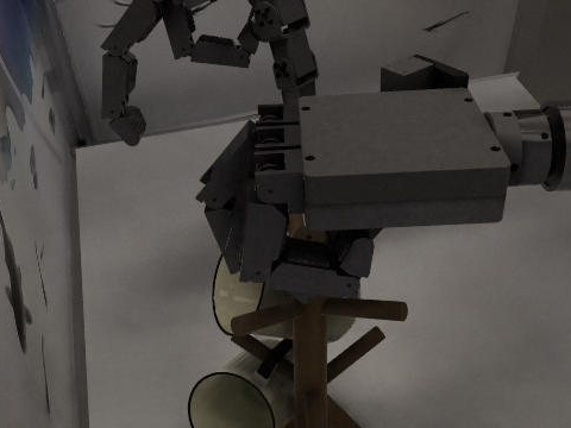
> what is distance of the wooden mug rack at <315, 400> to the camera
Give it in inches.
approximately 21.9 inches
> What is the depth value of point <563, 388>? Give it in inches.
approximately 28.6 inches
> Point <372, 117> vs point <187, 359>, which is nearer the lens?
point <372, 117>
